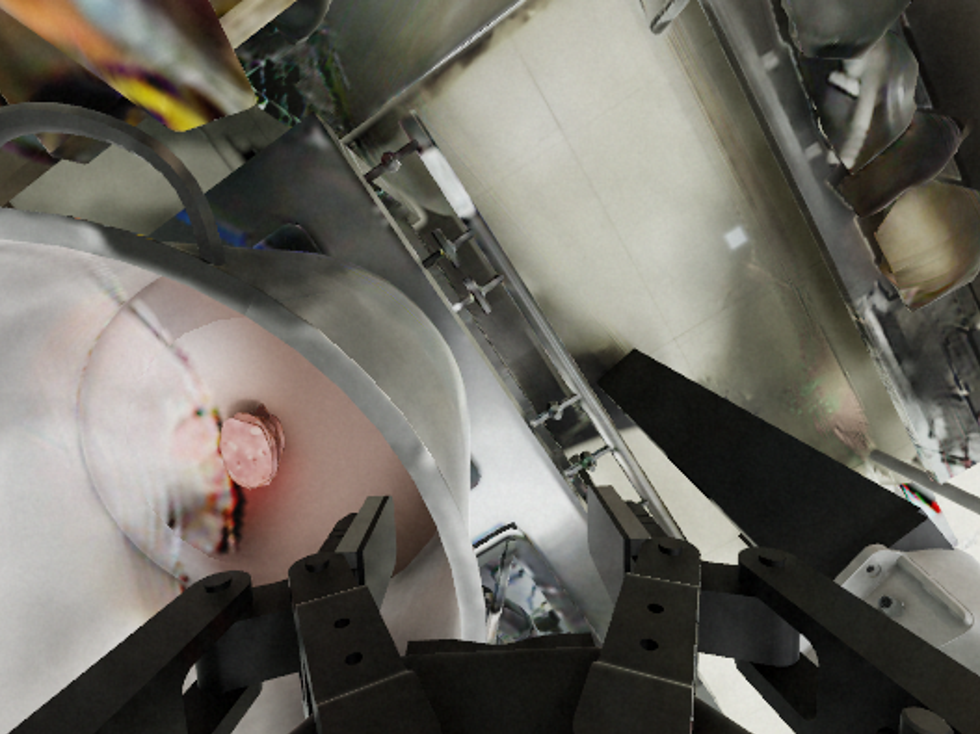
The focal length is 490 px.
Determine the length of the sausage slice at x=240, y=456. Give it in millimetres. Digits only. 59
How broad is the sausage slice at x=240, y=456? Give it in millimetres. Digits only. 39
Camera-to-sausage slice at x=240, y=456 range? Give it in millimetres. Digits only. 399
